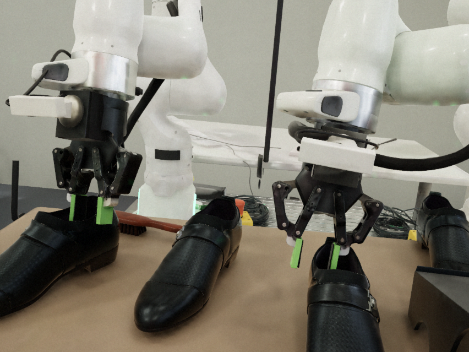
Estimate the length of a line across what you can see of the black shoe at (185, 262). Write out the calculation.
Real span: about 7.7 cm
Edges: (168, 252), (215, 281)
Span in pixels = sqrt((215 - 168)^2 + (281 - 252)^2) = 55 px
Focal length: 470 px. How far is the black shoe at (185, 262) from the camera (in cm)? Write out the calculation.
Depth = focal length * real span / span in pixels = 470 * 7.7 / 55 = 65.8 cm
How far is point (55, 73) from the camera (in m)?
0.60
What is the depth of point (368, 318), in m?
0.52
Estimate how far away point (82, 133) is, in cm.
59.7
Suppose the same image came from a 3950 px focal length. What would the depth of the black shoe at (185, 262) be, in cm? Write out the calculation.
Depth = focal length * real span / span in pixels = 3950 * 7.7 / 55 = 553.0 cm
